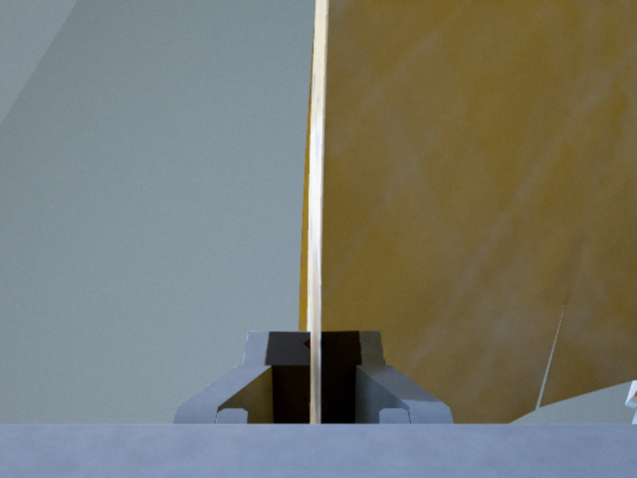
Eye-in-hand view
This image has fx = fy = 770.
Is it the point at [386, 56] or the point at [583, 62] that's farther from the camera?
The point at [583, 62] is more distant.
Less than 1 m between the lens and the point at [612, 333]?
Yes
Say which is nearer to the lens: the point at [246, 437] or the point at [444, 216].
The point at [246, 437] is in front.
